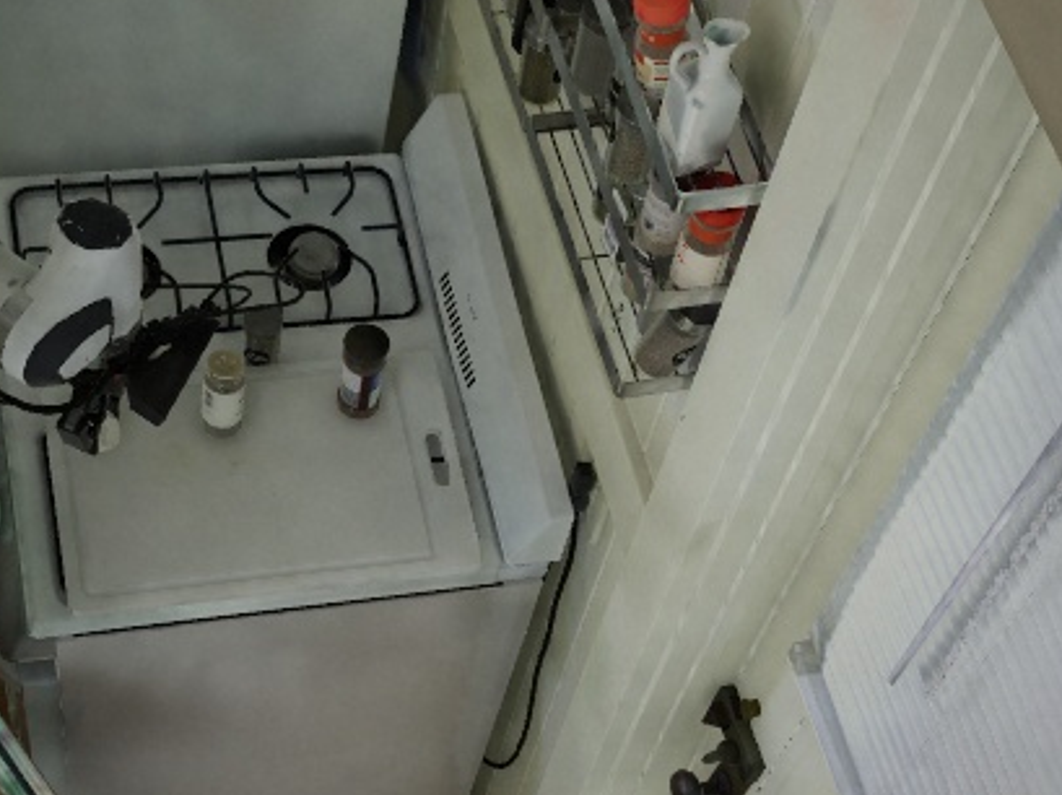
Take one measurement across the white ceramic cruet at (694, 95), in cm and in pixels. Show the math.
Actual size: about 5.9 cm
Endpoints: (664, 89), (739, 104)
Size in pixels = sqrt((739 - 664)^2 + (104 - 89)^2) = 76 px
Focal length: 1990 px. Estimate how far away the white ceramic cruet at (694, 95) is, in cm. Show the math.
Distance = focal length * actual size / size in pixels = 1990 * 5.9 / 76 = 154.5 cm
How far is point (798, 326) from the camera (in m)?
1.552
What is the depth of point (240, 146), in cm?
248.6
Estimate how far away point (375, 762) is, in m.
2.603
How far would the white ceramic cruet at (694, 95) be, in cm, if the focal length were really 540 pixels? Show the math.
Distance = focal length * actual size / size in pixels = 540 * 5.9 / 76 = 41.9 cm
